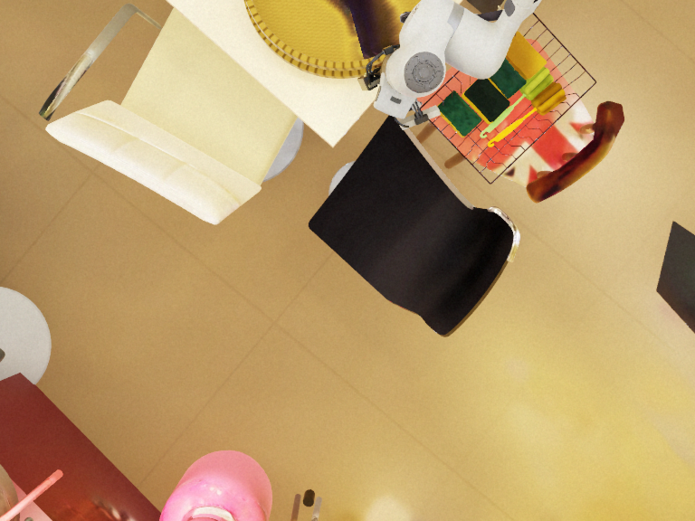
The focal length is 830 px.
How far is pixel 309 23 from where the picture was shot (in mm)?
1777

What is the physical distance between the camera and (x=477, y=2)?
2.75 metres

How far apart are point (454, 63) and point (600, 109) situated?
735 millimetres

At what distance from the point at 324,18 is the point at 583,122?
0.78 m

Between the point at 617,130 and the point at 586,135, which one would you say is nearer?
the point at 617,130

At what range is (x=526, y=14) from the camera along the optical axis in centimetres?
138.5

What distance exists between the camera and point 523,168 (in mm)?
2156

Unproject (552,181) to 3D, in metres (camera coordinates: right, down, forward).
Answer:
(0.503, -0.194, 2.040)

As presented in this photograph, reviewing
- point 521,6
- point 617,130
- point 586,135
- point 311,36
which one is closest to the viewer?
point 521,6

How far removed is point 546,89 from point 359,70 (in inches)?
23.46

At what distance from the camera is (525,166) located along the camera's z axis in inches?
84.86

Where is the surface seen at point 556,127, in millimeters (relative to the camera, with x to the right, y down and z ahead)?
(543, -346, 2153)

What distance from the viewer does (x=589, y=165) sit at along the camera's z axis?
6.650ft

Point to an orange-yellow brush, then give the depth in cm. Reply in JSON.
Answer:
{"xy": [551, 91], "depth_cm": 210.0}

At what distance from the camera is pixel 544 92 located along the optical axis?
211.7cm

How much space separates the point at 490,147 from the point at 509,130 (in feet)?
0.21

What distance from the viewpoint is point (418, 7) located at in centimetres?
142.8

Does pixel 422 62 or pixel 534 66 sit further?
pixel 534 66
